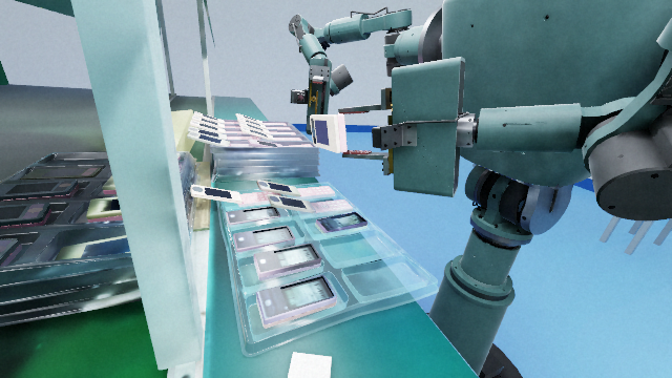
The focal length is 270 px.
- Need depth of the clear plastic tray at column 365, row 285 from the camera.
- Around 437 millimeters.
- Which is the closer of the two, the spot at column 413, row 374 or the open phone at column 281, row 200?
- The spot at column 413, row 374.
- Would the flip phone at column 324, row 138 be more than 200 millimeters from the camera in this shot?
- Yes.
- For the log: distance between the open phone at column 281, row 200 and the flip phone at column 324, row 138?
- Around 238 millimeters.
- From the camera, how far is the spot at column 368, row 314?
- Around 385 millimeters.
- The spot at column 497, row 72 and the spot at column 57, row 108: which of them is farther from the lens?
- The spot at column 57, row 108.
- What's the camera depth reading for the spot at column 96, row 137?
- Around 1007 millimeters.
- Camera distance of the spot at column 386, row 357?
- Around 329 millimeters.
